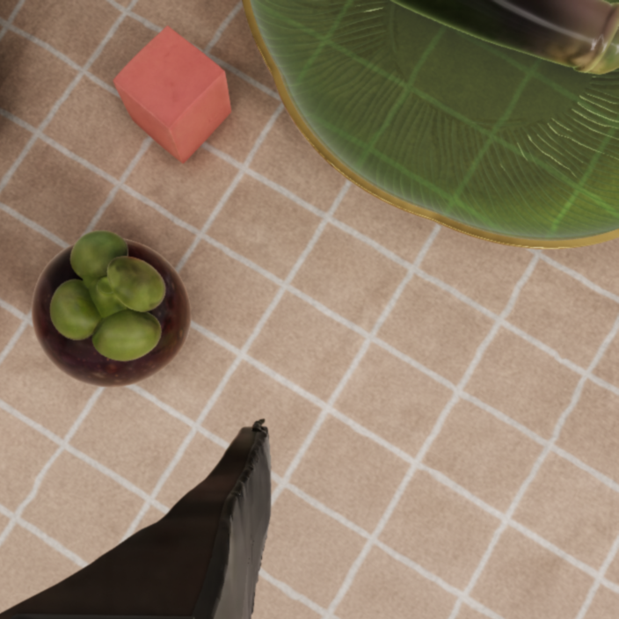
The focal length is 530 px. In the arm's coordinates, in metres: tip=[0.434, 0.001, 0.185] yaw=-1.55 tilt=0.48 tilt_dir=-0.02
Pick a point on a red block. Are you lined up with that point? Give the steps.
Red block: pixel (178, 91)
Going straight down, the gripper lands at: (383, 428)
Gap right in the image ≈ -0.093 m
Gap up in the image ≈ 0.144 m
Image right, in the arm's axes = (cos(yaw), sin(yaw)) = (cos(-1.55), sin(-1.55)) = (0.021, -1.000)
Image up, in the arm's axes = (-sin(yaw), cos(yaw)) = (1.000, 0.021)
Move = gap right × image right + gap up × image up = -0.093 × (0.021, -1.000) + 0.144 × (1.000, 0.021) = (0.142, 0.096) m
Target = tip + move = (0.434, 0.001) + (0.142, 0.096) = (0.576, 0.097) m
Length of the move = √(0.142² + 0.096²) = 0.171 m
Lined up (within 0.02 m)? 0.171 ≥ 0.02, so no
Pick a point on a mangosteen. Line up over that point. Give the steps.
Mangosteen: pixel (77, 314)
Going straight down, the gripper lands at: (383, 428)
Gap right in the image ≈ -0.119 m
Gap up in the image ≈ 0.042 m
Image right, in the arm's axes = (cos(yaw), sin(yaw)) = (cos(-1.55), sin(-1.55)) = (0.021, -1.000)
Image up, in the arm's axes = (-sin(yaw), cos(yaw)) = (1.000, 0.021)
Move = gap right × image right + gap up × image up = -0.119 × (0.021, -1.000) + 0.042 × (1.000, 0.021) = (0.040, 0.120) m
Target = tip + move = (0.434, 0.001) + (0.040, 0.120) = (0.474, 0.121) m
Length of the move = √(0.040² + 0.120²) = 0.126 m
Lined up to begin with (within 0.02 m)? 0.126 ≥ 0.02, so no
